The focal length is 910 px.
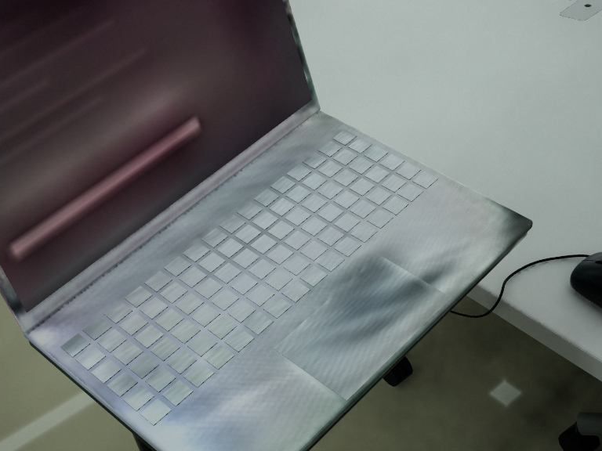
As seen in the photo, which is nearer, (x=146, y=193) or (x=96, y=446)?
(x=146, y=193)

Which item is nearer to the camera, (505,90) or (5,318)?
(505,90)

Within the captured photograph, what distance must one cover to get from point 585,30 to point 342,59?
316 millimetres

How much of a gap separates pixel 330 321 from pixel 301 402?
6.7cm

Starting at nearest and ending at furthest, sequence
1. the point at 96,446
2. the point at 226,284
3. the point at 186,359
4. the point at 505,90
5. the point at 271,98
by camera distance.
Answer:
1. the point at 186,359
2. the point at 226,284
3. the point at 271,98
4. the point at 505,90
5. the point at 96,446

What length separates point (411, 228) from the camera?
669 mm

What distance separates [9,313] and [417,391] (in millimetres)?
941

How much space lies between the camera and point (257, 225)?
0.68 m

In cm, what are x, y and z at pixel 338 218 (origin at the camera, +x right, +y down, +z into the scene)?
(2.8, -0.6, 67.9)

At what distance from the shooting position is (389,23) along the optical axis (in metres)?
1.27

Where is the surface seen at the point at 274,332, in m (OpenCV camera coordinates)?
(-0.018, 0.072, 0.606)

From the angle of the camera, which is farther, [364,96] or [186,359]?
[364,96]

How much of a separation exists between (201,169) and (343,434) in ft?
3.47

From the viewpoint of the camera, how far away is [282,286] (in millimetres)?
633

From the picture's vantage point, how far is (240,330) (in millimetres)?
607

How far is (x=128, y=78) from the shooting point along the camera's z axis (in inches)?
24.69

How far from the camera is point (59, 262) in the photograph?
0.62 meters

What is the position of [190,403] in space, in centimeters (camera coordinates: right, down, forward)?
(-7.0, 11.3, 57.0)

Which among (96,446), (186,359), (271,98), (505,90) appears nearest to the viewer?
(186,359)

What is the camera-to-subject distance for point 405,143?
1045 mm

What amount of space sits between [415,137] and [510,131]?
108 mm

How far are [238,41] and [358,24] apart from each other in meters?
0.62

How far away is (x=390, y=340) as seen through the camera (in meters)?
0.60
